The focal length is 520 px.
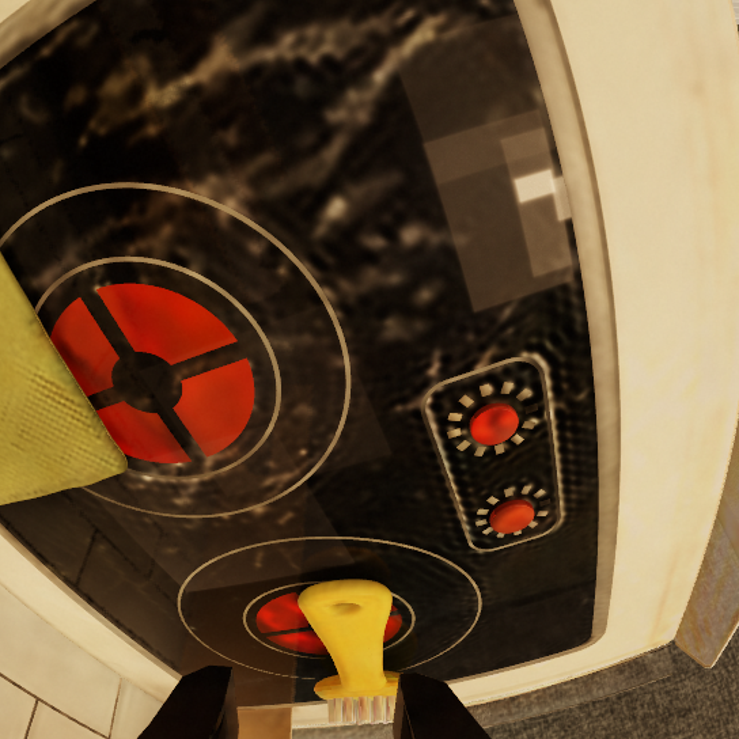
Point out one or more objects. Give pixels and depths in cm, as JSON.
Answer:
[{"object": "green cloth", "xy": [7, 405], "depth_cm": 10.5}, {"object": "yellow brush", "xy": [348, 641], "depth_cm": 16.1}]

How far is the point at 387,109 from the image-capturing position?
8.1 centimetres

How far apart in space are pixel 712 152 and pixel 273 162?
0.300 feet

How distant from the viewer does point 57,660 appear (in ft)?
0.588

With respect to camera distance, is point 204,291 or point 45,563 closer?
point 204,291

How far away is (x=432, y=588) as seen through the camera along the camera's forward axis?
160mm

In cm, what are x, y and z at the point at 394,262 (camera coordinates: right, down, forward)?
(0.5, -2.0, 9.7)

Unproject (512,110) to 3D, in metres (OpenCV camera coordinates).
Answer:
(0.026, -0.045, 0.081)

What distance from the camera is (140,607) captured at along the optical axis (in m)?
0.163

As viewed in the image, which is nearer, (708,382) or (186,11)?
(186,11)

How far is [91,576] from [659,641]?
0.270 meters

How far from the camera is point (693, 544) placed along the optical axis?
0.556ft

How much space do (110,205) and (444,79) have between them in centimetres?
6.4

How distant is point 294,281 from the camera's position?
0.320ft

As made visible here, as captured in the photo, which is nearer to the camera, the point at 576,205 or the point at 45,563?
the point at 576,205

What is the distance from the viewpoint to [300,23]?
71 millimetres

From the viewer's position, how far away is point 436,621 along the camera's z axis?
173 mm
